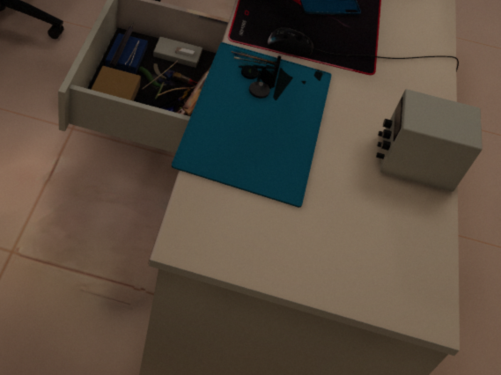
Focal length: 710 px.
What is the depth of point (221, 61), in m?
1.832
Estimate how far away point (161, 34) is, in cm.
210.6
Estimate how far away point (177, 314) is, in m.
1.583
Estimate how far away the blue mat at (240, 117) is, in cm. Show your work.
Real size ≈ 29.9 cm
Edges: (196, 103), (316, 141)
Size in pixels = √((316 - 196)² + (141 - 103)²) = 126 px
Distance from the camera = focal length · real size / size in pixels = 710 · 29.9 / 126 = 168.5 cm
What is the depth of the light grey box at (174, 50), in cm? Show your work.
Real size ≈ 13.1 cm
Edges: (155, 46), (199, 57)
Size in pixels = √((199 - 155)² + (57 - 46)²) = 45 px
Distance from the camera = focal length · real size / size in pixels = 710 · 13.1 / 45 = 206.7 cm
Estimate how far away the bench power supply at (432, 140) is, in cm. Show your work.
Real size ≈ 22.2 cm
Edges: (385, 128), (479, 153)
Size in pixels = √((479 - 385)² + (153 - 128)²) = 97 px
Distance from the camera = focal length · real size / size in pixels = 710 · 22.2 / 97 = 162.5 cm
